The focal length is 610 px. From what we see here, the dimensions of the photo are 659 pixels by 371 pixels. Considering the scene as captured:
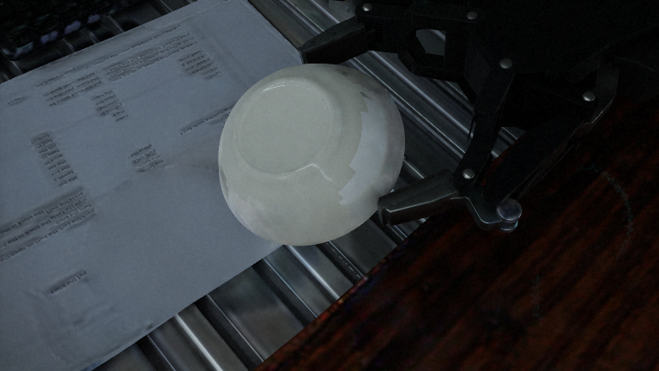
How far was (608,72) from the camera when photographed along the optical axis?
29.3 centimetres

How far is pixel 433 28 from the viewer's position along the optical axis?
0.995 ft

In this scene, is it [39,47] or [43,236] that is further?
[39,47]

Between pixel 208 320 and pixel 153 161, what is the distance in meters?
0.113

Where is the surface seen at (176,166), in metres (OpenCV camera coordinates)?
(-0.101, -0.013, 0.400)

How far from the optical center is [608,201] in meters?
0.418

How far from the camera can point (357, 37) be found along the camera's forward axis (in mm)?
321

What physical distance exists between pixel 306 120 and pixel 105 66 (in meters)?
0.227

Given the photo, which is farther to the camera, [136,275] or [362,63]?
[362,63]

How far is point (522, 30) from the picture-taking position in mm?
286

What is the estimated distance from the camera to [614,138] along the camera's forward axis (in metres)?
0.448

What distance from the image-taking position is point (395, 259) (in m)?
0.379

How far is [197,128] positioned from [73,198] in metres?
0.092

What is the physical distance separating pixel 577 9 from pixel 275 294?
22.4 centimetres

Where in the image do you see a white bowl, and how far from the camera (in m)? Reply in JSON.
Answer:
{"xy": [295, 171], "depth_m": 0.270}

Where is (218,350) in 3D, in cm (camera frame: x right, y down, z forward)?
(-6.3, 9.3, 34.1)

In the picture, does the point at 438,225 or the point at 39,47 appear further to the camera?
the point at 39,47

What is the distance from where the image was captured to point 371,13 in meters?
0.316

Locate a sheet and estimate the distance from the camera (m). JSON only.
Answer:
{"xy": [99, 361], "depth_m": 0.330}
